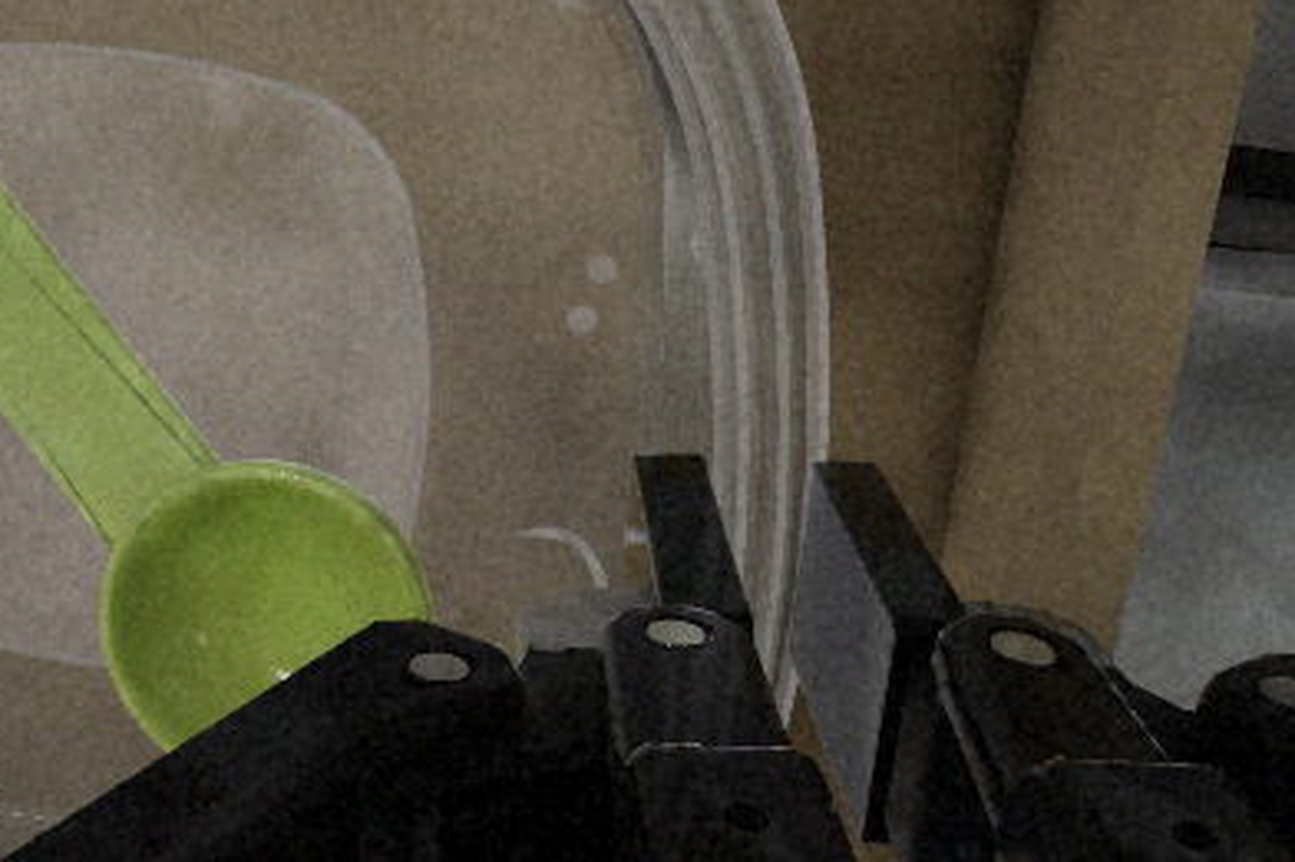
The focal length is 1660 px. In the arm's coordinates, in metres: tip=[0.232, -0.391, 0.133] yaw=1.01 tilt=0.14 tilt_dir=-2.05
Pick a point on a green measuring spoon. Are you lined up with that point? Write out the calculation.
Green measuring spoon: at (213, 546)
Going straight down, the gripper lands at: (726, 112)
Gap right in the picture ≈ -0.065 m
Gap up in the picture ≈ -0.022 m
Picture right, in the arm's axes = (cos(yaw), sin(yaw)) = (cos(1.01), sin(1.01)) = (0.532, 0.847)
Picture up, in the arm's axes = (-sin(yaw), cos(yaw)) = (-0.847, 0.532)
Move = gap right × picture right + gap up × picture up = -0.065 × (0.532, 0.847) + (-0.022) × (-0.847, 0.532) = (-0.016, -0.067) m
New position = tip + move = (0.232, -0.391) + (-0.016, -0.067) = (0.216, -0.458) m
Distance to move = √((-0.016)² + (-0.067)²) = 0.069 m
Lined up (within 0.02 m)? 0.069 ≥ 0.02, so no
